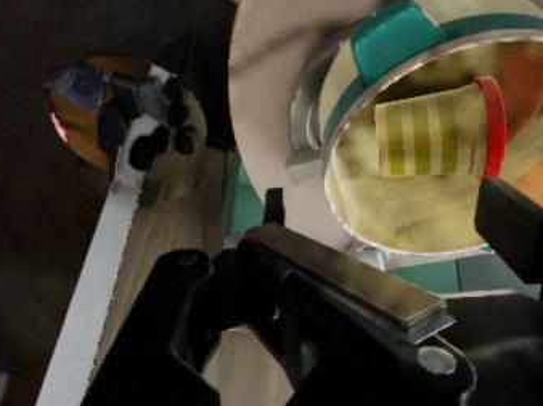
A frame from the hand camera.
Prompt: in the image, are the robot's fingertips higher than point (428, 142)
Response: No.

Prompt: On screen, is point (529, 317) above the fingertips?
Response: No.

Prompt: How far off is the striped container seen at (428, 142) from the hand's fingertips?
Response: 5.3 centimeters.

